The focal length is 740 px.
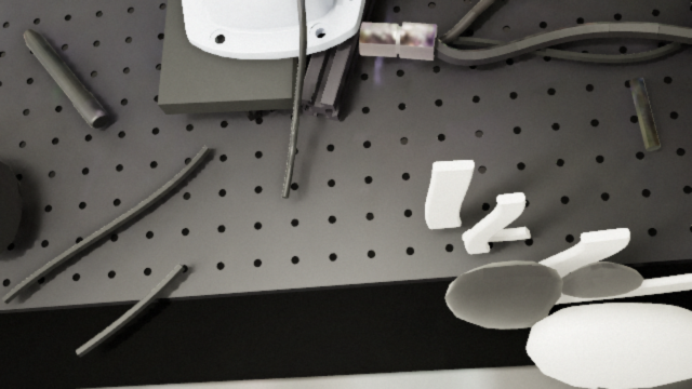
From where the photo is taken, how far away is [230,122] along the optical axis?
2.026 ft

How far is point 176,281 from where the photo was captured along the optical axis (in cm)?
58.1

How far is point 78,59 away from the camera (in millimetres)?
656

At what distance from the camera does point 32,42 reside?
25.46 inches

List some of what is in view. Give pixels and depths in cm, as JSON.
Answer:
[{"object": "white oval disc", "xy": [580, 357], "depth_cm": 42.4}]

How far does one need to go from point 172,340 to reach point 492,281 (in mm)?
276

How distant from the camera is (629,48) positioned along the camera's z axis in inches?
23.29

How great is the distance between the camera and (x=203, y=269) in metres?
0.581

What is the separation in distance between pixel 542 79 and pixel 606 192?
0.105 metres

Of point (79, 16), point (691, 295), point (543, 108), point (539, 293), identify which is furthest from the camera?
point (79, 16)

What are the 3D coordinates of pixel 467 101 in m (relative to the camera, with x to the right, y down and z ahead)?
(0.098, -0.075, 0.596)

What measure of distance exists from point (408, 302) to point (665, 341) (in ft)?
0.651

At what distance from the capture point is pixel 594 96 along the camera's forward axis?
583mm

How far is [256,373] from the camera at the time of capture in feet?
1.852

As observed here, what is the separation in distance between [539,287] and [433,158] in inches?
7.03

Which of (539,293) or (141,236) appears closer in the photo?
(539,293)

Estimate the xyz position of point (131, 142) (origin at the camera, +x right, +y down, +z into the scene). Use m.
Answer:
(-0.181, -0.044, 0.624)

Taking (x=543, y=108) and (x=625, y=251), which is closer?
(x=625, y=251)
